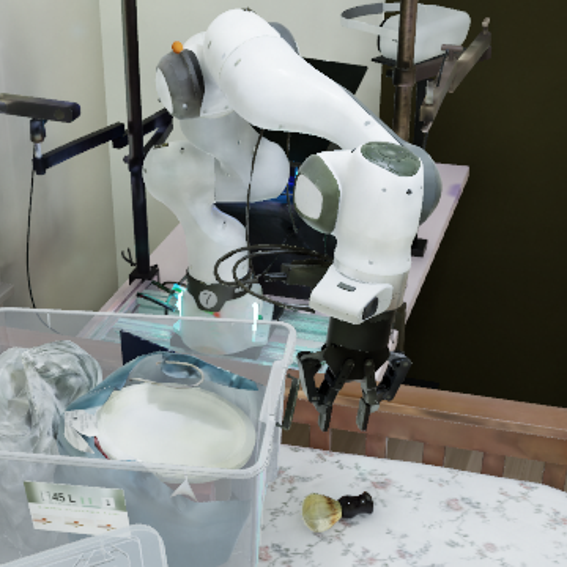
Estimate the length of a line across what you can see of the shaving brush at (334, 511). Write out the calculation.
Physical size ≈ 11.4 cm
Edges: (302, 513), (373, 510)
Apparent size = √((373 − 302)² + (513 − 510)²) = 71 px
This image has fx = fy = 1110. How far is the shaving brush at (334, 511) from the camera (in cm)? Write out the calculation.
Depth = focal length × physical size / apparent size = 1110 × 11.4 / 71 = 178.2 cm
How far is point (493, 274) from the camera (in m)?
3.11
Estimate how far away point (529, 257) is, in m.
3.04
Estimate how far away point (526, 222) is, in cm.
300.4
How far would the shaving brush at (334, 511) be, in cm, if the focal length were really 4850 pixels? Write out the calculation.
Depth = focal length × physical size / apparent size = 4850 × 11.4 / 71 = 778.7 cm
